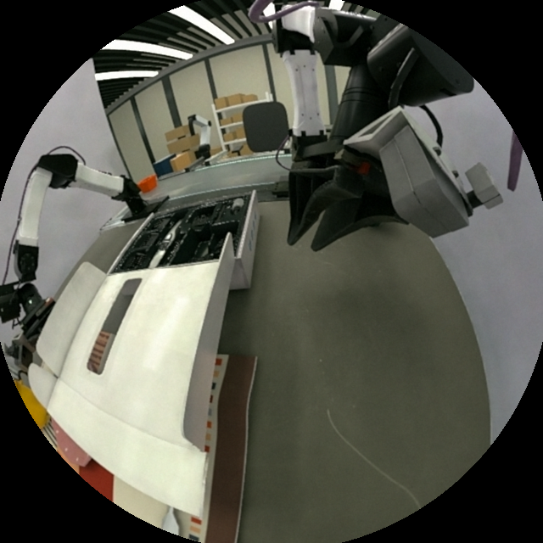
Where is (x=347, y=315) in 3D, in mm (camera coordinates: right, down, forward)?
(96, 55, 227)

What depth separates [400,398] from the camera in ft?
0.47

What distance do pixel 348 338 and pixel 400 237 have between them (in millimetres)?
236

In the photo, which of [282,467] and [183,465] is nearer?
[183,465]

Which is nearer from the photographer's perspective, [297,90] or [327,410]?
[327,410]

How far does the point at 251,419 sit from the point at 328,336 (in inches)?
5.07

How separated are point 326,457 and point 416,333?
0.589 ft

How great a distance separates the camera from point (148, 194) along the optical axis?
78.6 cm

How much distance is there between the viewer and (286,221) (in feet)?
1.27

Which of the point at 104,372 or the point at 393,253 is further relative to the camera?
the point at 393,253

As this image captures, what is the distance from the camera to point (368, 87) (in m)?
0.09

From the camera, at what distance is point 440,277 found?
23.2 centimetres

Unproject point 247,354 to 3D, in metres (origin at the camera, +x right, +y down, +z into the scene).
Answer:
(-0.029, 0.097, 0.212)

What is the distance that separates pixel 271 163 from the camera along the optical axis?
72.0cm

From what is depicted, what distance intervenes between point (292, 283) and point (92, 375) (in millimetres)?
298

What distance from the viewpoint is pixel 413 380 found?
151 millimetres

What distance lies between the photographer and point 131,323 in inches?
7.21
